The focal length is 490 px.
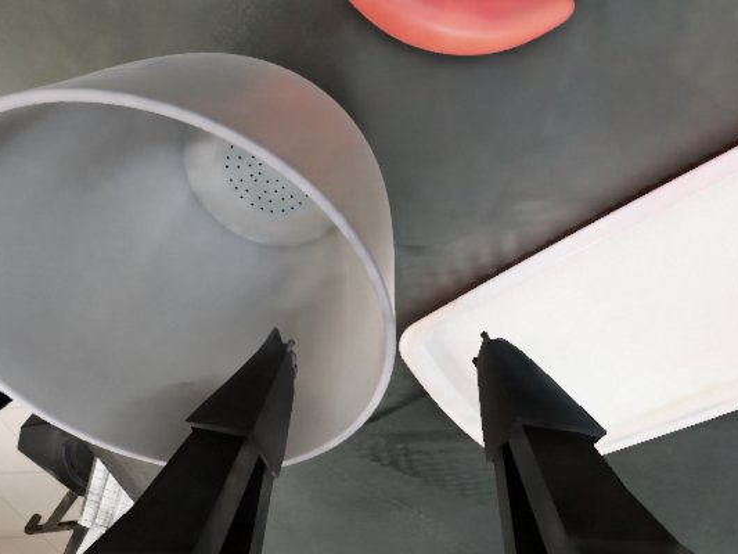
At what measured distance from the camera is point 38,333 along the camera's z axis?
6.37 inches

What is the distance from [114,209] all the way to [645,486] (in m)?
0.358

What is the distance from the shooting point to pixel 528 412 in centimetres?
9.1

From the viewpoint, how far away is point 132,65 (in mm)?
120

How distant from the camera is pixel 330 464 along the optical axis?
1.129ft

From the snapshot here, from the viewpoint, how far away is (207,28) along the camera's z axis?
189 mm

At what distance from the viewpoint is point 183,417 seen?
0.177m

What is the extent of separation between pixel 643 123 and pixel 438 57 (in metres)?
0.086

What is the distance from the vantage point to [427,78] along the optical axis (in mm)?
190

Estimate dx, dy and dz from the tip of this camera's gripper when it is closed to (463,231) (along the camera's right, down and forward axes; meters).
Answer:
(0.040, -0.042, 0.100)

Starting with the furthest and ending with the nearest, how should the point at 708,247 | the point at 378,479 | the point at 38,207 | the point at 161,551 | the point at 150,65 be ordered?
1. the point at 378,479
2. the point at 708,247
3. the point at 38,207
4. the point at 150,65
5. the point at 161,551

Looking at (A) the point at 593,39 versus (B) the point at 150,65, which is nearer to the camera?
(B) the point at 150,65

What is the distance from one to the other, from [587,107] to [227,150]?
0.150 meters

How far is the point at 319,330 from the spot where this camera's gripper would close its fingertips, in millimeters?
77

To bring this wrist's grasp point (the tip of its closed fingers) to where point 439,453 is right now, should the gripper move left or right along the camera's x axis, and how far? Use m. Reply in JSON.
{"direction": "right", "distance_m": 0.043}

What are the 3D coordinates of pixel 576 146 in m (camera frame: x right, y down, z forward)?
(0.086, -0.054, 0.198)

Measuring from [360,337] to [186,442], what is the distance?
3.34 inches

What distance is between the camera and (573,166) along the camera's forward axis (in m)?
0.203

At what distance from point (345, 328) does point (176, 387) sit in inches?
2.62

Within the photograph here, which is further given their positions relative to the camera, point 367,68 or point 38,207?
point 367,68

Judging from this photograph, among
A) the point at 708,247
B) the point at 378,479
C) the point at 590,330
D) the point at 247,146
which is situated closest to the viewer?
the point at 247,146

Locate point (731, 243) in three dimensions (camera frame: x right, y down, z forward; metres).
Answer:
(0.164, -0.015, 0.213)

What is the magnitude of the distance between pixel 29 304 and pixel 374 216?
118mm

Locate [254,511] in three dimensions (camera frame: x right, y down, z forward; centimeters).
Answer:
(-2.4, 4.8, 10.1)

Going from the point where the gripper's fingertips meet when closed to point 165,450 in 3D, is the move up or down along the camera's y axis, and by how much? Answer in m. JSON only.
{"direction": "down", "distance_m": 0.038}

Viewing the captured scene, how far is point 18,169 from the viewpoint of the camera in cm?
14.3
